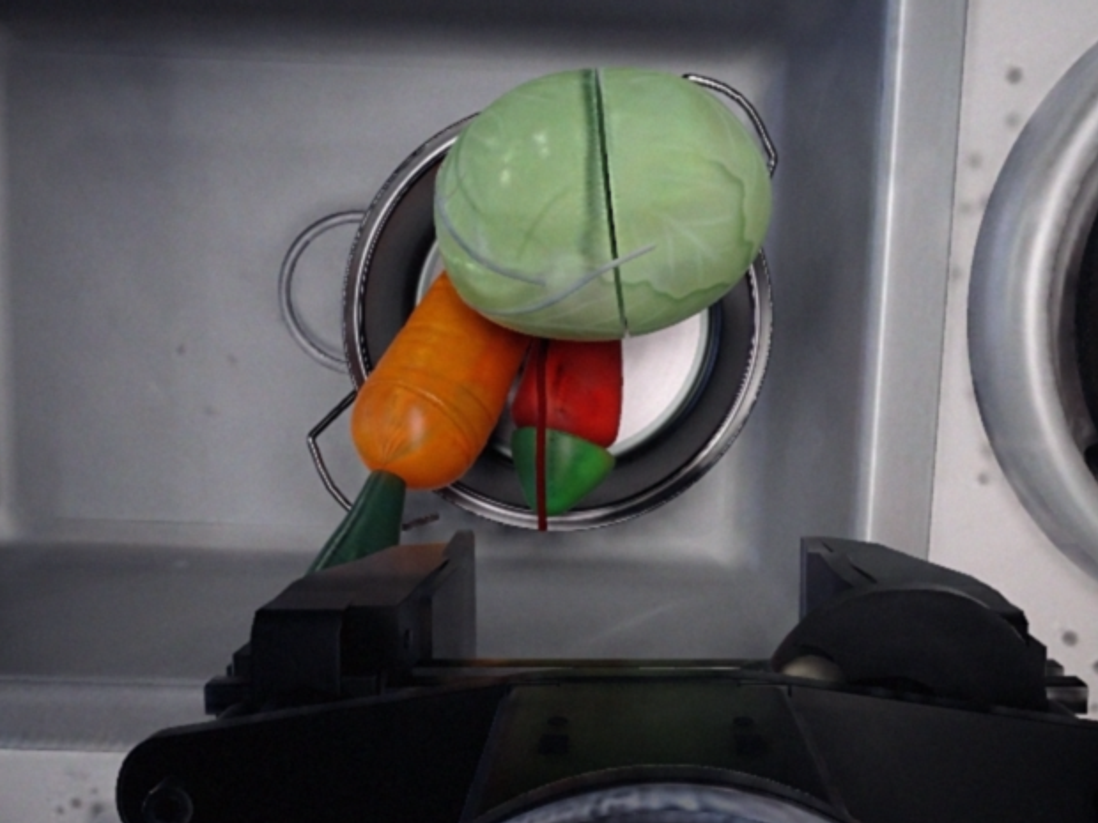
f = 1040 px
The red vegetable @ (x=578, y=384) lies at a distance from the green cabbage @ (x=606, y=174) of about 2.0 inches.
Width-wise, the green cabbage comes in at 2.7 inches.
